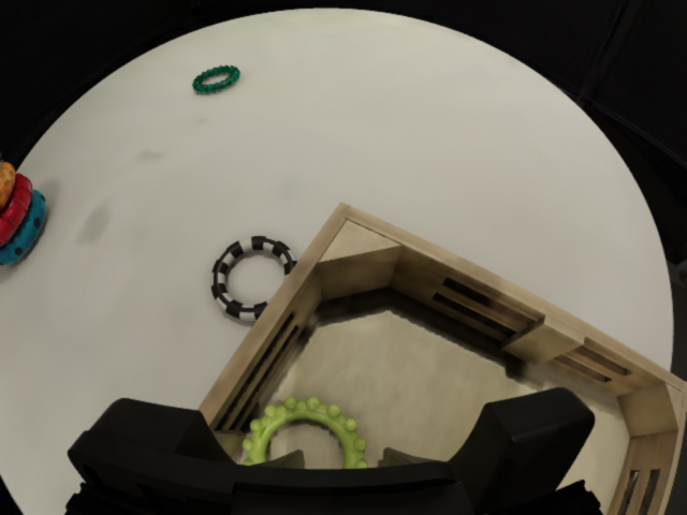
> How far away from the viewer does pixel (647, 418) sit in inches? Use a full sentence.
The image puts pixel (647, 418) at a depth of 4.8 inches.
> Give the depth of pixel (246, 486) relative to the camera. Use inches. Use a full sentence.
Seen from the camera, pixel (246, 486) lies at a depth of 1.2 inches.
> Depth reading at the dark green ring at (235, 71) in inches? Use a full sentence.
The distance between the lens and the dark green ring at (235, 71) is 13.1 inches.
> Is pixel (146, 62) nearer to the camera than the light green ring at (352, 459), or the other way round? Use a full sentence.
From the camera's viewpoint, the closer of the light green ring at (352, 459) and pixel (146, 62) is the light green ring at (352, 459).
> i need the depth for pixel (189, 201)
Use inches. Use a full sentence.
The range from the camera to pixel (189, 201) is 9.3 inches.
> Compute the norm of the vector from pixel (146, 62) to the blue ring at (25, 239). Use inches. Use a full sentence.
Going straight from pixel (146, 62) to the blue ring at (25, 239) covers 15.6 inches.
> Of pixel (259, 190) and pixel (421, 293), is the latter farther from the camera? Answer yes or no.
no
> Find the depth of the blue ring at (25, 239). Use inches. Use a full sentence.
From where the picture was taken, the blue ring at (25, 239) is about 7.7 inches away.
